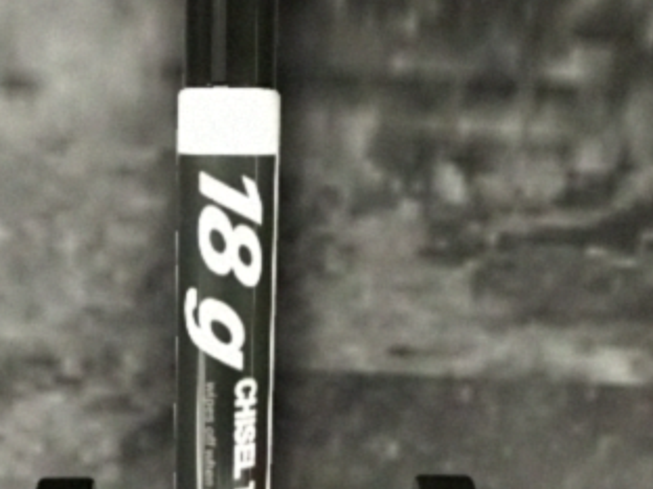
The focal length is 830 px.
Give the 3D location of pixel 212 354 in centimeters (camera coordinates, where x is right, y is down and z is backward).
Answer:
(-2.0, 1.9, -14.0)

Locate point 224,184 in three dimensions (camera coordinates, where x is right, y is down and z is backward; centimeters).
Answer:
(-1.7, -1.0, -13.7)

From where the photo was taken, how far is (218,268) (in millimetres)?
138

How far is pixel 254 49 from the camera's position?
0.449 feet

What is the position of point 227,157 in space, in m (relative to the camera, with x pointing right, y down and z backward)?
(-0.017, -0.014, -0.136)

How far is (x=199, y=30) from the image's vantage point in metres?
0.136

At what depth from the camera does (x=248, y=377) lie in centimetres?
14.2

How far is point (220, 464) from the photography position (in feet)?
0.468

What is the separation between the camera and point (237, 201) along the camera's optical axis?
13.8cm

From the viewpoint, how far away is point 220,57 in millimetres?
135

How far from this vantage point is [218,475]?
0.143 meters

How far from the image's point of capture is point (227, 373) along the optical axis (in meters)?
0.141

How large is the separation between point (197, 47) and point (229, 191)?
0.079 feet
